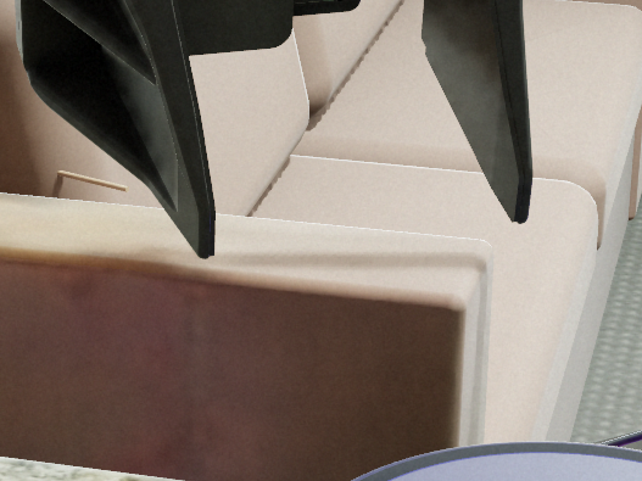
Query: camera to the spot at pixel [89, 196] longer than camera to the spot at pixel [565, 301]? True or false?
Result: False.
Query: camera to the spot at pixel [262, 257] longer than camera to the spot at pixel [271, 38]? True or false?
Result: True.
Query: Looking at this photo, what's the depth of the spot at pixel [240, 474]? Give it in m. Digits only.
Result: 1.74
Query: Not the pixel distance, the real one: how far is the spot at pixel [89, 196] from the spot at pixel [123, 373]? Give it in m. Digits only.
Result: 0.23
